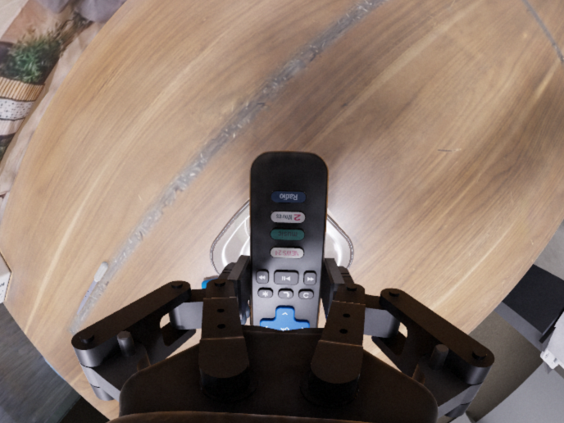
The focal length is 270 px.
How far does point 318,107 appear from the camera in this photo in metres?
0.279

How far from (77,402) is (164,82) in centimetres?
196.3

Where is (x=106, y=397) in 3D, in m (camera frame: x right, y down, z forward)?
(-0.059, 0.063, 0.060)

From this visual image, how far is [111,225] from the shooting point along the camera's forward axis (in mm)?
314

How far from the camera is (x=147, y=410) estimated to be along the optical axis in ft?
0.142

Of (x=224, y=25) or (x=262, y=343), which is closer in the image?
(x=262, y=343)

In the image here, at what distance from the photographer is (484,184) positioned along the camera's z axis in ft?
0.940

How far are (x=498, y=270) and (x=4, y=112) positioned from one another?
0.748 m

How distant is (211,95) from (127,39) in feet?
0.535

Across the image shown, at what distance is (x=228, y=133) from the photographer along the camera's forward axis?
0.288m

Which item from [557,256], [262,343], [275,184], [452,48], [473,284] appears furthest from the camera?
[557,256]

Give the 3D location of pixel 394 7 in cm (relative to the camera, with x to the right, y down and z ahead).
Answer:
(14.5, -26.0, 24.8)

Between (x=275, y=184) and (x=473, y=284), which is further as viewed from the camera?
(x=473, y=284)

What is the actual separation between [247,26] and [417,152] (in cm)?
25.3

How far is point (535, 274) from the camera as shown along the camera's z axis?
0.455 metres

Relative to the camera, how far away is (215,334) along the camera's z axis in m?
0.069

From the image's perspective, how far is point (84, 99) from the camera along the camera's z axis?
0.923ft
